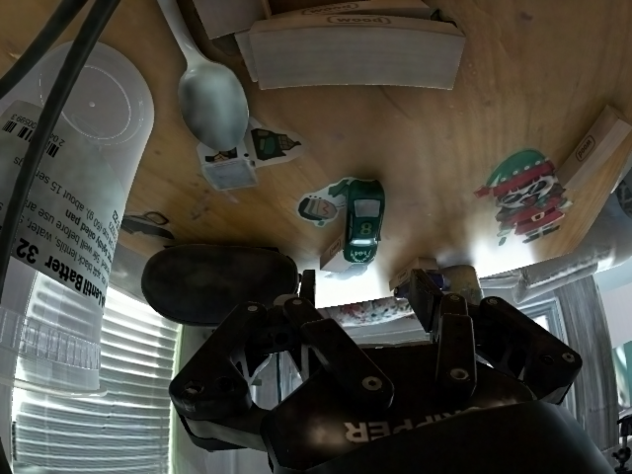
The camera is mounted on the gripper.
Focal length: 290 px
**What is the distance between the camera and the wooden block at <355, 56>?
a) 14.0 centimetres
b) 8.6 centimetres
c) 23.0 centimetres
d) 37.7 centimetres**
b) 8.6 centimetres

**Give me the depth of the spot at pixel <220, 221>.
a) 48.1 centimetres
b) 33.5 centimetres
c) 23.3 centimetres**
c) 23.3 centimetres

**How far does the camera sit from the spoon at <220, 111>?
a) 12.9 centimetres
b) 19.5 centimetres**
a) 12.9 centimetres

**Find the depth of the spot at pixel <421, 225>.
a) 23.9 centimetres
b) 34.2 centimetres
c) 49.1 centimetres**
a) 23.9 centimetres

**Give the depth of the green toy car at <361, 233> relative to the camera.
a) 19.6 centimetres
b) 37.8 centimetres
c) 72.9 centimetres**
a) 19.6 centimetres

**Guess how far the spot at pixel <227, 283> is from the lens.
a) 22.7 centimetres
b) 64.1 centimetres
c) 38.1 centimetres
d) 107.9 centimetres**
a) 22.7 centimetres

